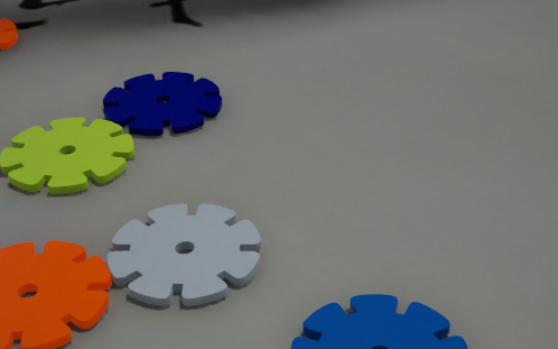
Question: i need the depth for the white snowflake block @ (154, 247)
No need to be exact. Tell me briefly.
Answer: About 0.19 m.

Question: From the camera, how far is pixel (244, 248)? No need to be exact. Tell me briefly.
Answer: Roughly 0.19 m from the viewpoint.

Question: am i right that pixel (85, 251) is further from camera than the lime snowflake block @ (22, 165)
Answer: no

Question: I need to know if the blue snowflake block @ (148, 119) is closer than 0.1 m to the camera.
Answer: no

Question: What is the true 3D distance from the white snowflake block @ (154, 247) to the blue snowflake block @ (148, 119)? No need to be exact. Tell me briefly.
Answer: They're about 0.06 m apart.

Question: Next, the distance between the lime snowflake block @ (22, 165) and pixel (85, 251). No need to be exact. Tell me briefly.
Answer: The distance is about 0.04 m.

